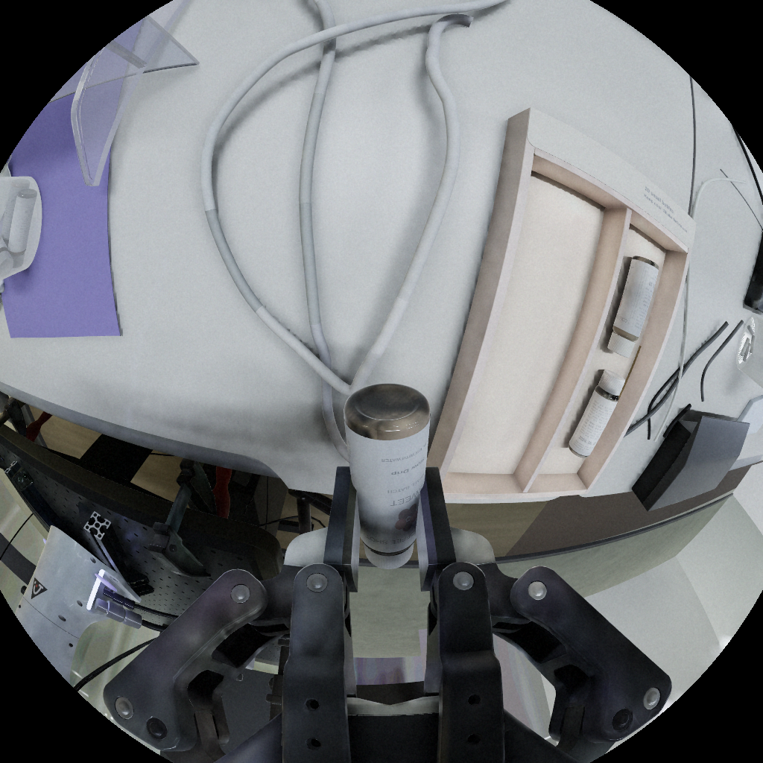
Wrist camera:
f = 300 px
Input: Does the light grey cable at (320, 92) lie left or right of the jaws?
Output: Left.
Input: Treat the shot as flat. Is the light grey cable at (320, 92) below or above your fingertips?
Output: Above.
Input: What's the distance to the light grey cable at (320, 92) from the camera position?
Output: 11.2 centimetres.
